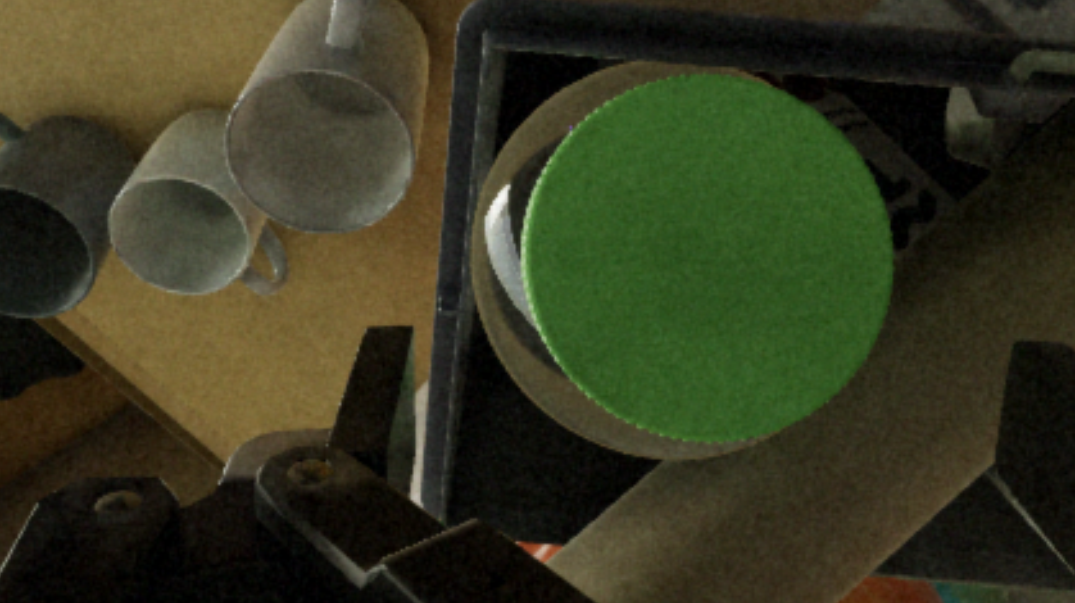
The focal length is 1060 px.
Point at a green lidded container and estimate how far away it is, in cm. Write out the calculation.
Location: (676, 291)
Opposite edges: (521, 259), (892, 259)
Apparent span = 892 − 521 = 371 px
Physical span ≈ 5.8 cm
Distance = focal length × physical span ÷ apparent span = 1060 × 5.8 ÷ 371 = 16.6 cm
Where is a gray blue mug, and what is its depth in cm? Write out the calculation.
Location: (75, 168)
Opposite edges: (16, 318), (42, 118)
Apparent span = √((42 − 16)² + (318 − 118)²) = 202 px
Physical span ≈ 11.4 cm
Distance = focal length × physical span ÷ apparent span = 1060 × 11.4 ÷ 202 = 59.8 cm
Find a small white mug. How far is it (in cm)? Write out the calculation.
Location: (183, 250)
Opposite edges: (155, 141), (216, 291)
Apparent span = √((216 − 155)² + (291 − 141)²) = 162 px
Physical span ≈ 8.9 cm
Distance = focal length × physical span ÷ apparent span = 1060 × 8.9 ÷ 162 = 58.2 cm
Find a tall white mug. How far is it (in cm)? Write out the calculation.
Location: (321, 173)
Opposite edges: (277, 220), (405, 7)
Apparent span = √((405 − 277)² + (220 − 7)²) = 249 px
Physical span ≈ 13.2 cm
Distance = focal length × physical span ÷ apparent span = 1060 × 13.2 ÷ 249 = 56.2 cm
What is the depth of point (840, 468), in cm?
22.7
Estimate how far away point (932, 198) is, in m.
0.309
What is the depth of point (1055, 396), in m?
0.140
